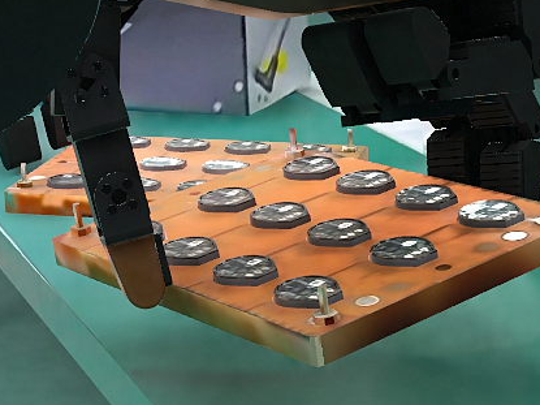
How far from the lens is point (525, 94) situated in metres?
0.75

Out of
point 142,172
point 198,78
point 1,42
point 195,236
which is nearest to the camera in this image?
point 1,42

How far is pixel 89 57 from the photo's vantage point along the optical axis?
658 millimetres

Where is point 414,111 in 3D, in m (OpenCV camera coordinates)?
(0.054, -0.034, 0.644)

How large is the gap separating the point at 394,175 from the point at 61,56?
0.39 metres

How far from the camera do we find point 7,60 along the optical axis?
1.349 ft

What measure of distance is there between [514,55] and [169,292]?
0.561 feet

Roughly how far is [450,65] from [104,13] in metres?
0.14

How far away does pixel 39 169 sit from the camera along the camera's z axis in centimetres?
105.7

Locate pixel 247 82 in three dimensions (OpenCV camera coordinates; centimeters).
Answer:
(-1.6, -8.7, 124.8)

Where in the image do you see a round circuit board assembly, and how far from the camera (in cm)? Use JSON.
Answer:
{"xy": [292, 168], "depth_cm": 81.3}

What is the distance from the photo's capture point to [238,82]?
4.095ft

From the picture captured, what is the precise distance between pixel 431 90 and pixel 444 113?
2.5 centimetres

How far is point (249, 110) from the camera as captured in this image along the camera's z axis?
125.5 cm

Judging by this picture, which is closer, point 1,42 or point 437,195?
point 1,42

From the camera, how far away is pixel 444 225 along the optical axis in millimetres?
720

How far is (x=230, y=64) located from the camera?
1.25 metres

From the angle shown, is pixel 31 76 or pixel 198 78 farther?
pixel 198 78
